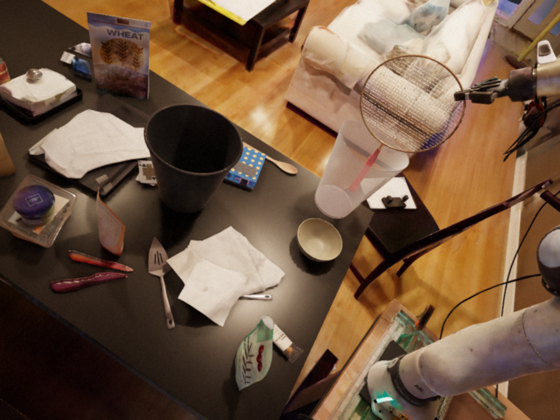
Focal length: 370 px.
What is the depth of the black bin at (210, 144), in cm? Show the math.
Actual span ≈ 30.3 cm
Edge pixels: (183, 103), (209, 199)
Apparent span = √((209 - 183)² + (199 - 103)²) = 99 px
Depth = focal length × actual span / apparent span = 370 × 30.3 / 99 = 113.2 cm
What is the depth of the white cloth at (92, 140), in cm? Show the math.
Actual span ≈ 30.4 cm
Edge pixels: (44, 155), (137, 127)
Apparent span = √((137 - 44)² + (155 - 127)²) = 97 px
Depth = focal length × actual span / apparent span = 370 × 30.4 / 97 = 116.0 cm
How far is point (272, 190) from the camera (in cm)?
141.5
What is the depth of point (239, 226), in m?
1.278
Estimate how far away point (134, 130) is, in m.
1.297
